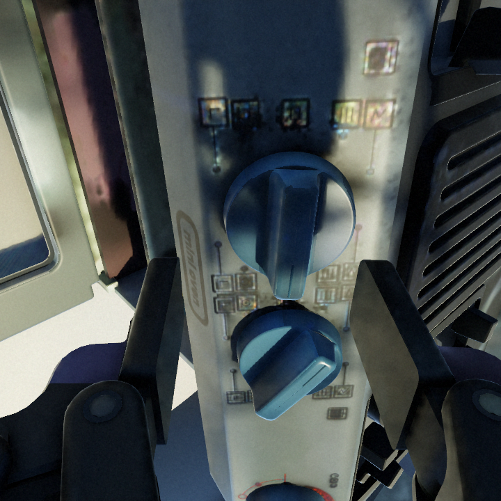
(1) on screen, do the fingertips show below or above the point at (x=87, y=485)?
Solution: above
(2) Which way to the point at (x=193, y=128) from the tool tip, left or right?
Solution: left
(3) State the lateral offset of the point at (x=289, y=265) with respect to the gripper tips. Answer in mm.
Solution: 6 to the right
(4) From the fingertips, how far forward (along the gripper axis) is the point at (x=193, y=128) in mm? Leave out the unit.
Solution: 34
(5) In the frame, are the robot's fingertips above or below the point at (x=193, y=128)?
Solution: below
